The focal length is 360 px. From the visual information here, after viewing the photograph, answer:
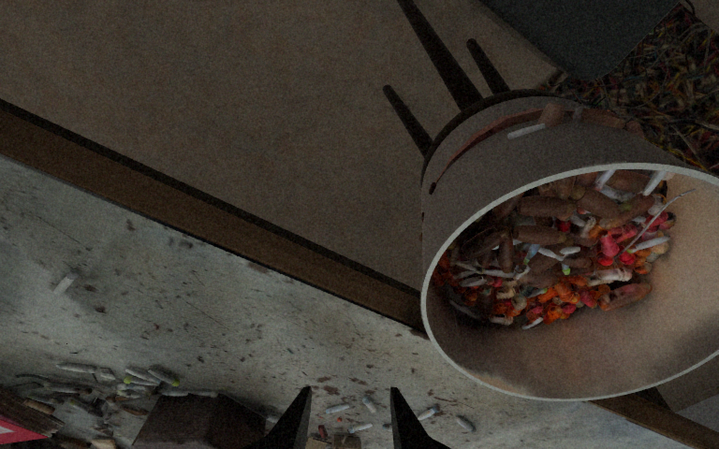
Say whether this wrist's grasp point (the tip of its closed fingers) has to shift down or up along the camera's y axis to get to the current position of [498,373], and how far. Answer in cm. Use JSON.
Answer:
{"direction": "down", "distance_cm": 5.3}

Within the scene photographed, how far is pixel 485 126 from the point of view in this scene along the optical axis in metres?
0.266

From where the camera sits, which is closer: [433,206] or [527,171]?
[527,171]

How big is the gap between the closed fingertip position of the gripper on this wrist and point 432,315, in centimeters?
13.7

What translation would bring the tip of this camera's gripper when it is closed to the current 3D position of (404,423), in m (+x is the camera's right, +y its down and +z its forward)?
(0.016, -0.002, -0.024)

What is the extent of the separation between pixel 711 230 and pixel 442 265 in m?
0.166

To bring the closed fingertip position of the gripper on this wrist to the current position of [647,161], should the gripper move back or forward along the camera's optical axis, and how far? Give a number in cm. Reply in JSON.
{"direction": "forward", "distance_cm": 3.8}

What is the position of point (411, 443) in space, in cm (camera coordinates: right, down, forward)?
(1.3, 5.6, 9.2)

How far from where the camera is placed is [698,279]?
23.6 centimetres

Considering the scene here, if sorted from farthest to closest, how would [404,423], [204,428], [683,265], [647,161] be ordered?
1. [204,428]
2. [683,265]
3. [647,161]
4. [404,423]

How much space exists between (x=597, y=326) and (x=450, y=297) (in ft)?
0.379

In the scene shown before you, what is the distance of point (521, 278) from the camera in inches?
10.72

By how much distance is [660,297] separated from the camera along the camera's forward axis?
0.261 metres

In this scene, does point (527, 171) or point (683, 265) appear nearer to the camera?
point (527, 171)

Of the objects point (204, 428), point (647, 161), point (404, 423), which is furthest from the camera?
point (204, 428)

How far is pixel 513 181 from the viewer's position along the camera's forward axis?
18.7 centimetres

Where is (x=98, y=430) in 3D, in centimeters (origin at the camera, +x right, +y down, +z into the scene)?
(-25.7, 20.3, 35.6)

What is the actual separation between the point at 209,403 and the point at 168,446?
4.0 centimetres

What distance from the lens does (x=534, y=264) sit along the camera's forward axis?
26.0 cm

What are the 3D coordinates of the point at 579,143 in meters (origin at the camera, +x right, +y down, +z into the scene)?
(0.118, -0.043, 0.194)

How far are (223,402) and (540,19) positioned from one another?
801 mm

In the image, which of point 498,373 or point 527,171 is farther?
point 498,373

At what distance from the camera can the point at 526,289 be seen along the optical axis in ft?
0.926

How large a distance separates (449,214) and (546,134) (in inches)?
2.92

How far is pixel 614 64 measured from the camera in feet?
2.392

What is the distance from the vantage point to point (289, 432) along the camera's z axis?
3.81 inches

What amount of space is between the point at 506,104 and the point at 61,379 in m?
0.430
